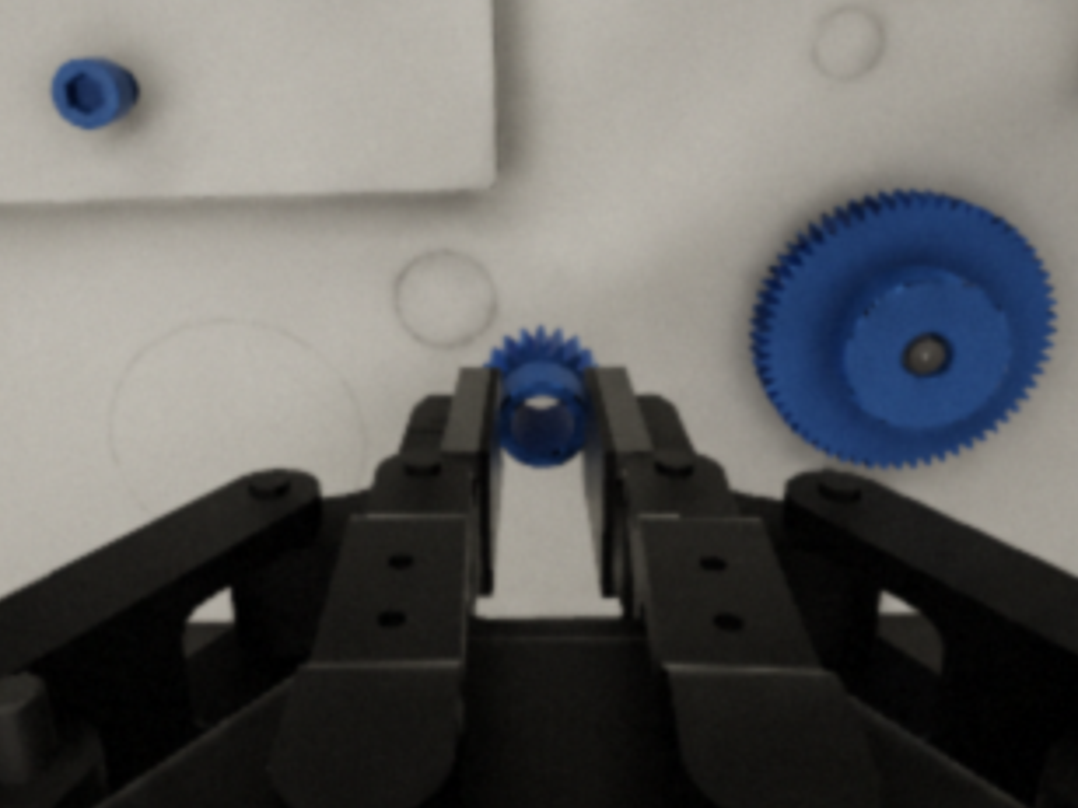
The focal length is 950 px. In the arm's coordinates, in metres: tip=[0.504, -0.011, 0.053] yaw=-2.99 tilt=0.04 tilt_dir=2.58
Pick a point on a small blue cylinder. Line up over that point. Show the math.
Small blue cylinder: pixel (106, 103)
Going straight down, the gripper lands at: (531, 319)
Gap right in the image ≈ -0.079 m
Gap up in the image ≈ 0.053 m
Image right, in the arm's axes = (cos(yaw), sin(yaw)) = (cos(-2.99), sin(-2.99)) = (-0.989, -0.151)
Image up, in the arm's axes = (-sin(yaw), cos(yaw)) = (0.151, -0.989)
Move = gap right · image right + gap up · image up = -0.079 · (-0.989, -0.151) + 0.053 · (0.151, -0.989) = (0.086, -0.040) m
New position = tip + move = (0.504, -0.011) + (0.086, -0.040) = (0.590, -0.051) m
Length of the move = √(0.086² + (-0.040)²) = 0.095 m
Already lined up (within 0.02 m)? 0.095 ≥ 0.02, so no
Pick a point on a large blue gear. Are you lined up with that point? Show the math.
Large blue gear: pixel (869, 299)
Going straight down, the gripper lands at: (531, 319)
Gap right in the image ≈ 0.068 m
Gap up in the image ≈ 0.009 m
Image right, in the arm's axes = (cos(yaw), sin(yaw)) = (cos(-2.99), sin(-2.99)) = (-0.989, -0.151)
Image up, in the arm's axes = (-sin(yaw), cos(yaw)) = (0.151, -0.989)
Move = gap right · image right + gap up · image up = 0.068 · (-0.989, -0.151) + 0.009 · (0.151, -0.989) = (-0.066, -0.019) m
New position = tip + move = (0.504, -0.011) + (-0.066, -0.019) = (0.438, -0.030) m
Length of the move = √((-0.066)² + (-0.019)²) = 0.069 m
Lined up (within 0.02 m)? 0.069 ≥ 0.02, so no
